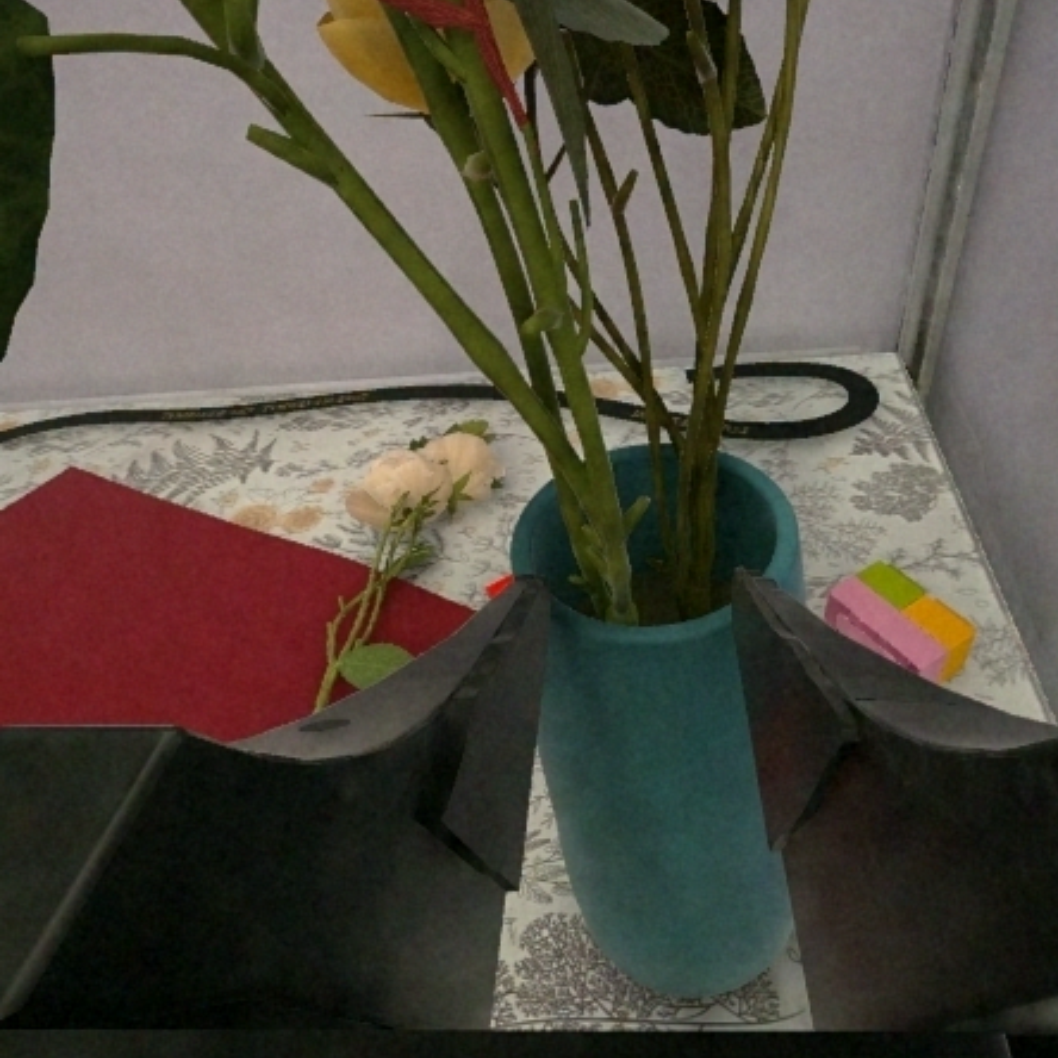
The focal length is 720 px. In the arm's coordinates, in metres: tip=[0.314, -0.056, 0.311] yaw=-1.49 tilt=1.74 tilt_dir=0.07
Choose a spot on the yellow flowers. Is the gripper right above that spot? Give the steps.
Yellow flowers: pixel (673, 86)
Where the gripper would land: (686, 938)
Offset right in the picture: about 0.015 m
Offset up in the picture: about 0.100 m
Picture right, in the arm's axes = (cos(yaw), sin(yaw)) = (cos(-1.49), sin(-1.49)) = (0.081, -0.997)
Picture up, in the arm's axes = (-sin(yaw), cos(yaw)) = (0.997, 0.081)
Move = offset right * picture right + offset up * picture up = 0.015 * (0.081, -0.997) + 0.100 * (0.997, 0.081) = (0.101, -0.007) m
Target = tip + move = (0.314, -0.056) + (0.101, -0.007) = (0.415, -0.063) m
Distance to move = sqrt(0.101^2 + (-0.007)^2) = 0.101 m
Lined up (within 0.02 m)? 0.101 >= 0.02, so no
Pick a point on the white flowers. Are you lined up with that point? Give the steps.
White flowers: pixel (463, 477)
Where the gripper would land: (686, 938)
Offset right in the picture: about -0.133 m
Offset up in the picture: about 0.289 m
Picture right, in the arm's axes = (cos(yaw), sin(yaw)) = (cos(-1.49), sin(-1.49)) = (0.081, -0.997)
Picture up, in the arm's axes = (-sin(yaw), cos(yaw)) = (0.997, 0.081)
Move = offset right * picture right + offset up * picture up = -0.133 * (0.081, -0.997) + 0.289 * (0.997, 0.081) = (0.277, 0.156) m
Target = tip + move = (0.314, -0.056) + (0.277, 0.156) = (0.591, 0.100) m
Distance to move = sqrt(0.277^2 + 0.156^2) = 0.318 m
Lined up (within 0.02 m)? 0.318 >= 0.02, so no
